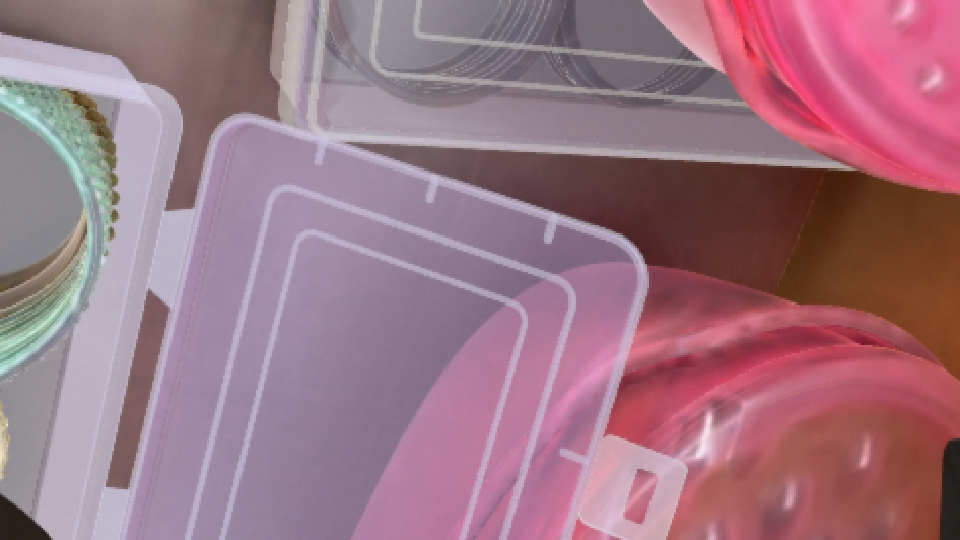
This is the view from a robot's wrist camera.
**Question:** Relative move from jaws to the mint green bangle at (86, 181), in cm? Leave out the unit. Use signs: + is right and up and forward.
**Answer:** (-7.5, 1.7, 11.9)

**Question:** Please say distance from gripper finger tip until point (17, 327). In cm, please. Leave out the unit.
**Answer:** 17.3

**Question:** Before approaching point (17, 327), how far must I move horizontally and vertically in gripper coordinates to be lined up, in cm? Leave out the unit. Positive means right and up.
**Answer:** (-10.0, -1.8)

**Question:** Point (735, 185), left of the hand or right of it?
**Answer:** right

